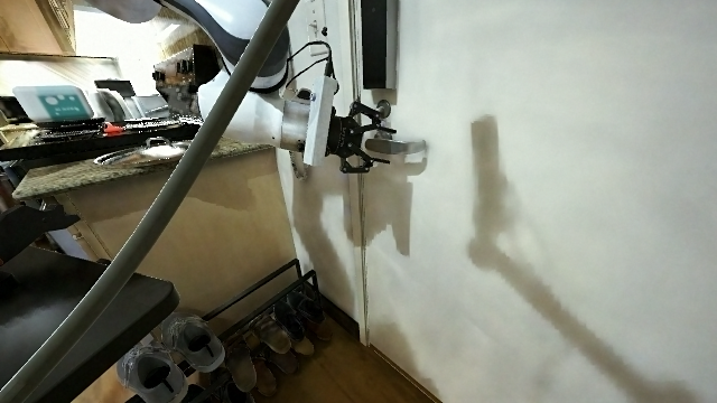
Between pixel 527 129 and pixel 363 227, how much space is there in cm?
48.7

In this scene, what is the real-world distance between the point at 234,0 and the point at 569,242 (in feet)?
2.012

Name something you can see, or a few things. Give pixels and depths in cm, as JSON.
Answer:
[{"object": "silver metal lid", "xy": [129, 157], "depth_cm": 65.8}, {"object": "sandal", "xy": [239, 372], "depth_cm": 77.7}, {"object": "grey sneakers", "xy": [207, 352], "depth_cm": 62.3}, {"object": "teal container", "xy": [74, 105], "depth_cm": 97.4}]

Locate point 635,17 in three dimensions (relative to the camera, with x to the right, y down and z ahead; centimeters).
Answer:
(32.0, -21.3, 25.8)

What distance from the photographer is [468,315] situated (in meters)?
0.574

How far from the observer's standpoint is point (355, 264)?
81.1 centimetres

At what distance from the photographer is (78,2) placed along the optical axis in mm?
1057

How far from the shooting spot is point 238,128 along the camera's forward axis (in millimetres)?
363

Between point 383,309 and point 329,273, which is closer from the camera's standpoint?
point 383,309

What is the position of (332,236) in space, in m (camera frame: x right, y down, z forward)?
(-0.102, 0.137, 0.865)

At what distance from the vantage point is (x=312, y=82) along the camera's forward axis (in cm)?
63.2

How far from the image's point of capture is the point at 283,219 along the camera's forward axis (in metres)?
1.045

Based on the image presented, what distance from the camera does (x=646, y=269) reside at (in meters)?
0.328

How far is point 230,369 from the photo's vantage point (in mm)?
784

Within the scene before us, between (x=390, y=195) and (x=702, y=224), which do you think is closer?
(x=702, y=224)

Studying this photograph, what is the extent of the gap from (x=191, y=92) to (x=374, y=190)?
1.021 m

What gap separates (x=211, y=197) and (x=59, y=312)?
2.193 ft

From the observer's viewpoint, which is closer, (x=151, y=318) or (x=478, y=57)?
(x=151, y=318)
